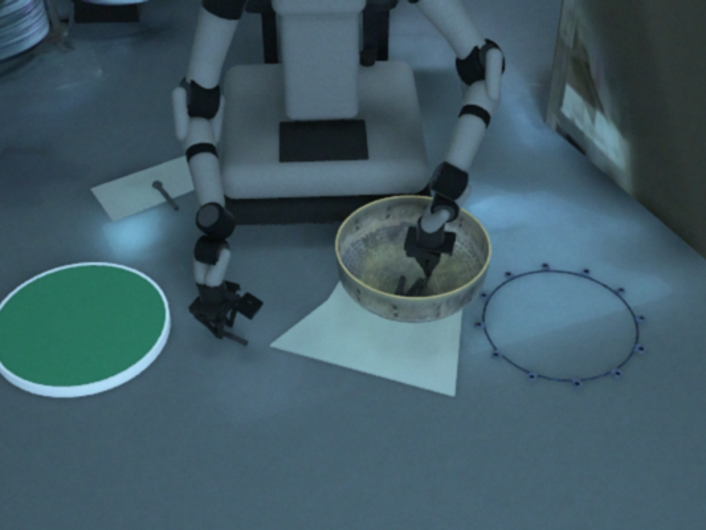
(1) Camera-to-board seen at <135, 184> range? Use m.
Solution: 2.66
(2) Find how much deeper the point at <107, 203> is than the point at <298, 9> in this image. Use m.
Solution: 0.36
(3) What's the camera depth reading for the green disc seen at <96, 341>? Use m.
Solution: 2.25
(4) Tell me how much more distant the point at <382, 36> is than the blue hoop seen at <543, 269>. Use m.
Solution: 0.52
